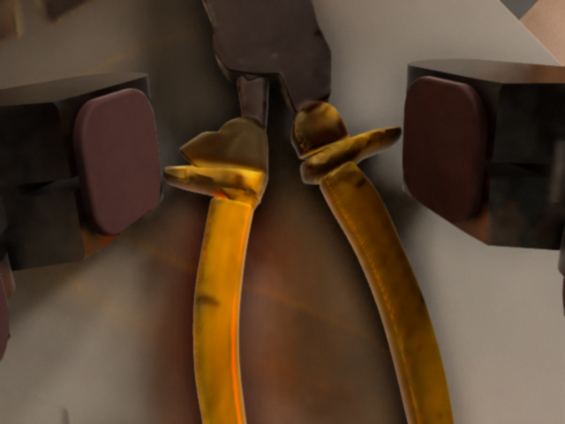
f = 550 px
Say the depth of the yellow handled pliers seen at [262, 36]. (in cm) No need to be exact.

14 centimetres.

Is the spot at pixel [545, 95] located more distant from the camera compared to the spot at pixel [362, 112]?

No.

From the camera, how far is the spot at pixel [249, 379]? (in cm) No need to be exact.

15 centimetres.

